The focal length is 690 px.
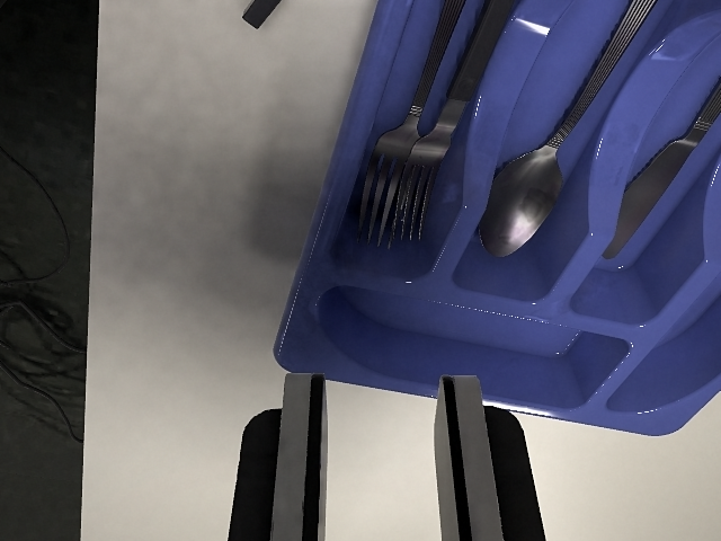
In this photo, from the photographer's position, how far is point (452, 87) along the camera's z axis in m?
0.323

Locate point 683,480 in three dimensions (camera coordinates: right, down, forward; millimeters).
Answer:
(285, 185, 605)

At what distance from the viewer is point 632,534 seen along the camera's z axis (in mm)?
679

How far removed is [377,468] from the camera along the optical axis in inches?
23.30

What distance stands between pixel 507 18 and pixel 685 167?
0.138 metres

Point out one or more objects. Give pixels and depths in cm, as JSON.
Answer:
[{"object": "ribbed fork", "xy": [385, 144], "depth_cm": 35.7}, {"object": "black knife", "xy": [259, 16], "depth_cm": 30.4}, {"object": "spoon", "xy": [519, 179], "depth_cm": 37.5}]

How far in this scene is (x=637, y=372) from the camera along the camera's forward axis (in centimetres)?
47.0

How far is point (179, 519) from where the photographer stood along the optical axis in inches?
25.88

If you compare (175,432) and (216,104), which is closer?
(216,104)

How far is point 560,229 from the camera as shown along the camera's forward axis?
375mm

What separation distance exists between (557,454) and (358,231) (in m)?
0.313

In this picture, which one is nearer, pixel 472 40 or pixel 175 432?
pixel 472 40

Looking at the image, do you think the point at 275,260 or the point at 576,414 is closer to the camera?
the point at 275,260

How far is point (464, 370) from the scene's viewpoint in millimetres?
452

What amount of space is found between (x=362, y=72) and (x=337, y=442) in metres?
0.356

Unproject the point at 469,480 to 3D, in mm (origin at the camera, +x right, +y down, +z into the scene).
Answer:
(17, 32, 106)

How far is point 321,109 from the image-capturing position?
349mm

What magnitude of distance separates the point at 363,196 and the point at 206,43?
0.365 feet
